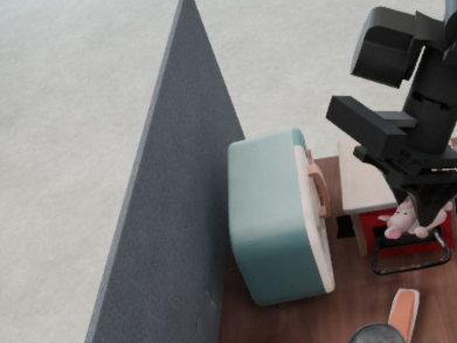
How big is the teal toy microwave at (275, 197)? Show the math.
True size ≈ 22.7 cm
Edge pixels: (263, 135), (295, 299)
Size in pixels = √((295 - 263)² + (299 - 135)²) = 167 px
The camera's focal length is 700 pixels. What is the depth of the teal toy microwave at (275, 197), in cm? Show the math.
Distance = focal length · true size / size in pixels = 700 · 22.7 / 167 = 95.1 cm
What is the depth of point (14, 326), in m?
1.994
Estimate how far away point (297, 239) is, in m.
0.840
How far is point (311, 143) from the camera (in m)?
2.200
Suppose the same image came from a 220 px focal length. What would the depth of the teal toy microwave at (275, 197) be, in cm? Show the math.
Distance = focal length · true size / size in pixels = 220 · 22.7 / 167 = 29.9 cm
